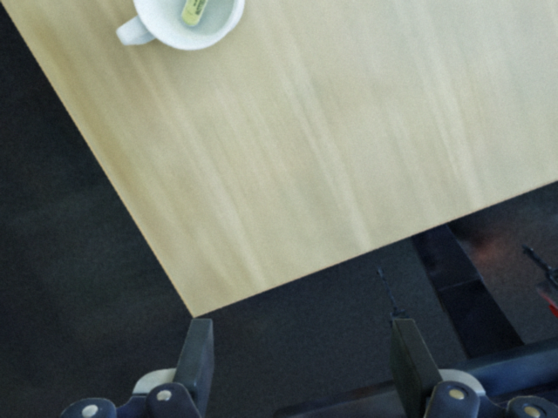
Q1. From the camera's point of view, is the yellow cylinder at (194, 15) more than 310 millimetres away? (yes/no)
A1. yes

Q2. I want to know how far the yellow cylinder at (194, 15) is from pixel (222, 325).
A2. roughly 1191 millimetres

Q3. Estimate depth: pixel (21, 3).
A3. roughly 498 millimetres

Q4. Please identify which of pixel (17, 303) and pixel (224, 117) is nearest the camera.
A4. pixel (224, 117)

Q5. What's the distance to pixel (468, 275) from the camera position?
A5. roughly 802 millimetres

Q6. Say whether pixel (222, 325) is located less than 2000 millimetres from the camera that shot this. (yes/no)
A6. yes

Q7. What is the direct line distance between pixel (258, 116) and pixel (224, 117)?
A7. roughly 39 millimetres

